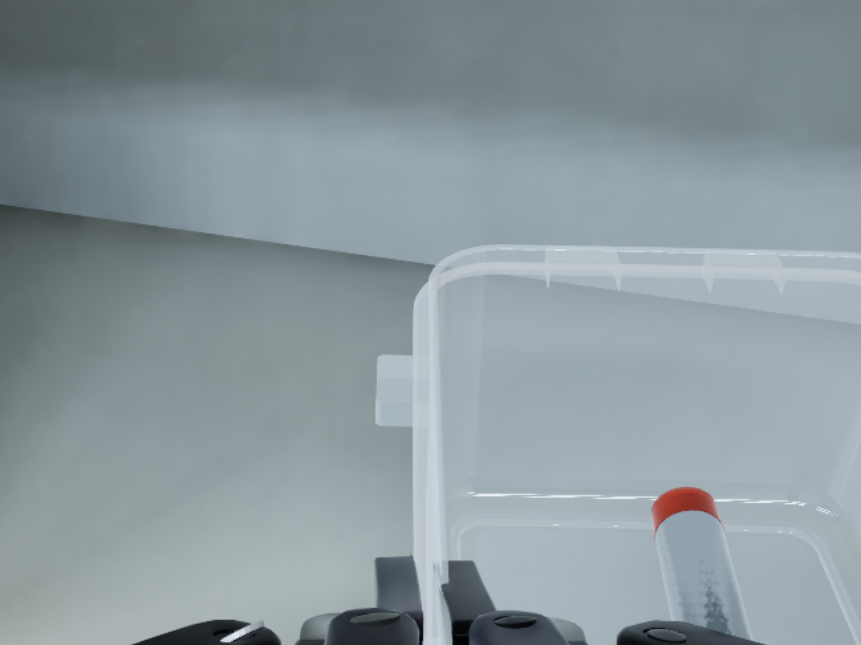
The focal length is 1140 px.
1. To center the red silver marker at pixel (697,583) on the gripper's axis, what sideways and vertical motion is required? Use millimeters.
Right by 65 millimeters; down by 12 millimeters
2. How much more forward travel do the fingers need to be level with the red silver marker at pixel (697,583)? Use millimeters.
About 63 millimeters
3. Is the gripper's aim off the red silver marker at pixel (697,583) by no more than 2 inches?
No
